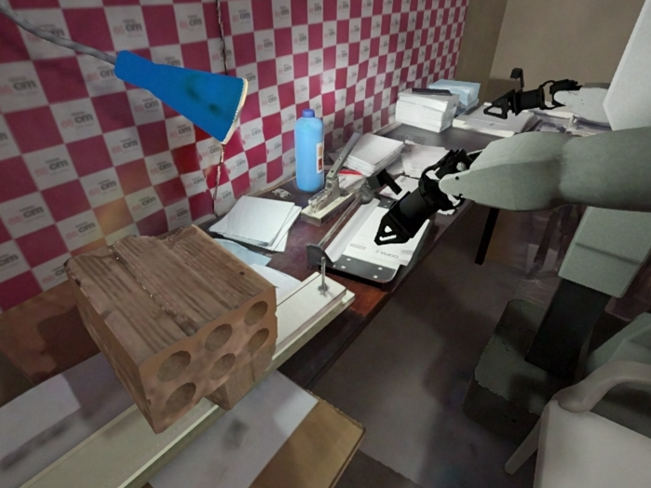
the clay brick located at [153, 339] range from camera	12.5 inches
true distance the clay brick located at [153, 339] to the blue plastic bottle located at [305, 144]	30.1 inches
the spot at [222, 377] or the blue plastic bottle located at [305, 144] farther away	the blue plastic bottle located at [305, 144]
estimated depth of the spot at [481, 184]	22.1 inches
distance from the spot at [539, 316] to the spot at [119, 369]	59.3 inches
